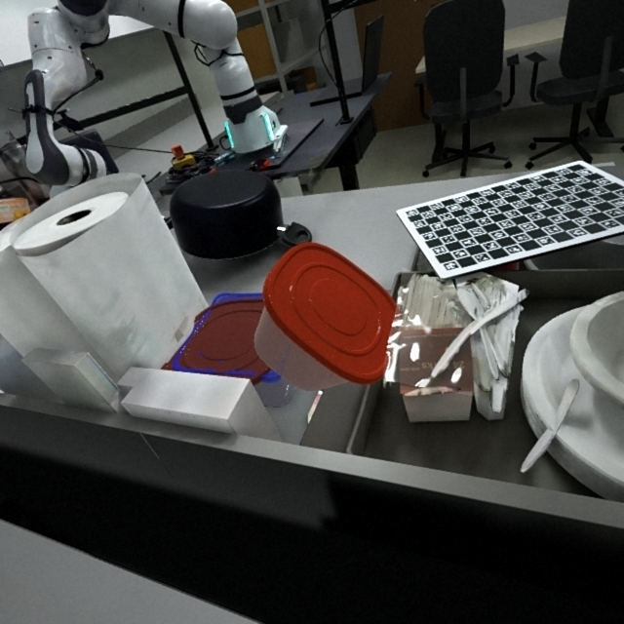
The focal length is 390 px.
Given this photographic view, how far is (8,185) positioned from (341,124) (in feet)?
4.76

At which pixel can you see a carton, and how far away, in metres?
(89, 390), 0.434 metres

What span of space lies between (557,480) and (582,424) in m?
0.05

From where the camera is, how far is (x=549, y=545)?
0.29 meters

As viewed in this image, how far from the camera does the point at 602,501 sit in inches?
10.41

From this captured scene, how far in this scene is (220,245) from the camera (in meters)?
0.79

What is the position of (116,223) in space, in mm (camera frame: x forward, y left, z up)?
(437, 218, 98)

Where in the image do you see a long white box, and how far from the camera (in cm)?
[189,398], 40.9 cm

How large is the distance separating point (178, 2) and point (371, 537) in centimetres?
126.6

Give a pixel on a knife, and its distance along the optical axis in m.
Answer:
(561, 414), 0.326 m

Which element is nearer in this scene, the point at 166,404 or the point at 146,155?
the point at 166,404

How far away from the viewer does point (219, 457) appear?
0.39 meters

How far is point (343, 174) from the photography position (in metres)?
2.21

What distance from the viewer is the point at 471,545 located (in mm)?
339

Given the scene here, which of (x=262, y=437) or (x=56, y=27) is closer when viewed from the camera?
(x=262, y=437)

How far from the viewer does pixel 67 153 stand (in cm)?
93.1

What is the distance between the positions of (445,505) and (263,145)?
119.8 cm

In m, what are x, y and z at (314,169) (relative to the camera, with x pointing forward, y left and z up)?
(1.100, -0.007, 0.401)

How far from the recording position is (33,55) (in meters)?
0.93

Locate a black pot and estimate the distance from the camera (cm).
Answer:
(212, 225), 76.3 cm

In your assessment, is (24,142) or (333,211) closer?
(333,211)
